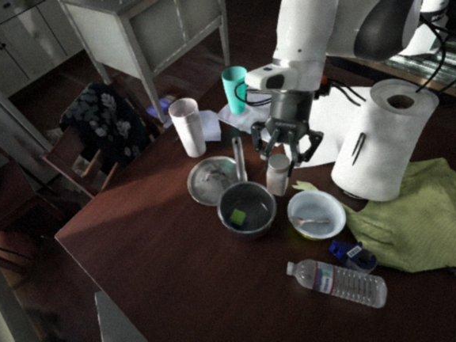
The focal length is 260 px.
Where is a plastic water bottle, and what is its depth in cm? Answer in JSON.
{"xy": [371, 285], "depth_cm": 54.6}
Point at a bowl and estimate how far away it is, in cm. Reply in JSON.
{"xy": [333, 210], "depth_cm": 68.8}
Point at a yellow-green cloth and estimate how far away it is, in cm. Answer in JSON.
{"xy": [451, 236], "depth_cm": 58.4}
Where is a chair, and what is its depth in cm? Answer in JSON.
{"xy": [99, 117], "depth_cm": 91.3}
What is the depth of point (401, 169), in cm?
60.2
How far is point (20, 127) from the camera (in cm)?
172.1
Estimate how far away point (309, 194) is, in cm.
70.2
